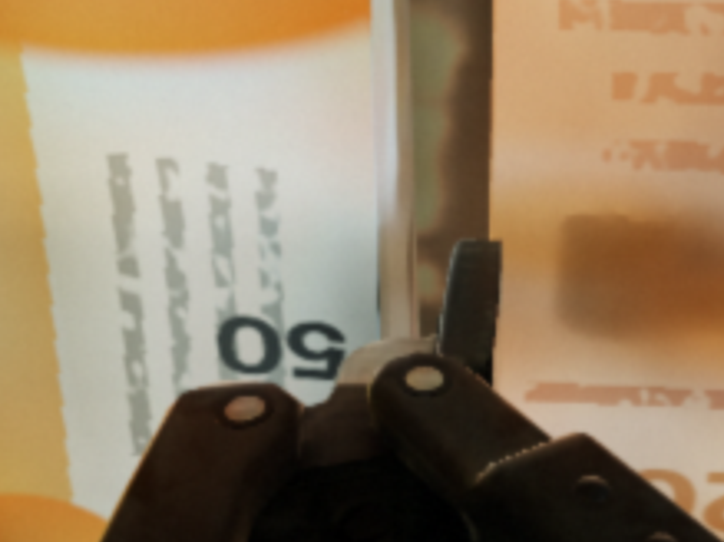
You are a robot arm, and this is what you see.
1. Is pixel (x=454, y=477) further back in the scene than pixel (x=279, y=368)? Yes or no?
no
2. Which one is less deep in the scene, pixel (x=656, y=166) or pixel (x=414, y=454)?
pixel (x=414, y=454)
3. i need the depth for pixel (x=292, y=18)
I need it in inches. Digits only.
6.0
4. How far into the scene is pixel (x=365, y=338), counting from the camera, in inches? Digits only.
6.6
5. What's the camera depth reading for pixel (x=530, y=117), in inches? Digits only.
6.6
